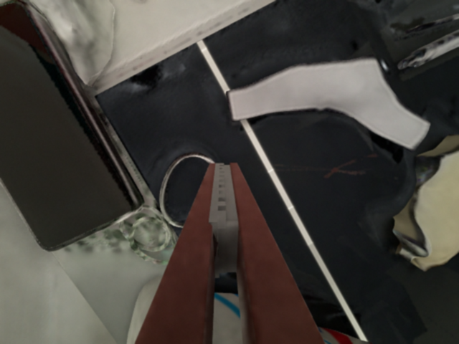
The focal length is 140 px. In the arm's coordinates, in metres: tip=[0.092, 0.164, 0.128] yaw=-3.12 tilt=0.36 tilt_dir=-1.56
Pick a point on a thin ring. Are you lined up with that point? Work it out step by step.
Thin ring: at (166, 216)
Where the gripper would land: (223, 175)
Gap right in the image: about -0.044 m
Gap up in the image: about -0.030 m
Image right, in the arm's axes = (cos(yaw), sin(yaw)) = (cos(-3.12), sin(-3.12)) = (-1.000, -0.022)
Image up, in the arm's axes = (-sin(yaw), cos(yaw)) = (0.022, -1.000)
Move = gap right * image right + gap up * image up = -0.044 * (-1.000, -0.022) + (-0.030) * (0.022, -1.000) = (0.043, 0.031) m
Target = tip + move = (0.092, 0.164) + (0.043, 0.031) = (0.135, 0.195) m
Length of the move = sqrt(0.043^2 + 0.031^2) = 0.053 m
Lined up (within 0.02 m)? 0.053 >= 0.02, so no
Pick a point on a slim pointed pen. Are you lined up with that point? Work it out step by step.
Slim pointed pen: at (430, 52)
Where the gripper would land: (223, 175)
Gap right in the image: about 0.155 m
Gap up in the image: about 0.089 m
Image right, in the arm's axes = (cos(yaw), sin(yaw)) = (cos(-3.12), sin(-3.12)) = (-1.000, -0.022)
Image up, in the arm's axes = (-sin(yaw), cos(yaw)) = (0.022, -1.000)
Move = gap right * image right + gap up * image up = 0.155 * (-1.000, -0.022) + 0.089 * (0.022, -1.000) = (-0.153, -0.092) m
Target = tip + move = (0.092, 0.164) + (-0.153, -0.092) = (-0.061, 0.072) m
Length of the move = sqrt((-0.153)^2 + (-0.092)^2) = 0.179 m
Lined up (within 0.02 m)? 0.179 >= 0.02, so no
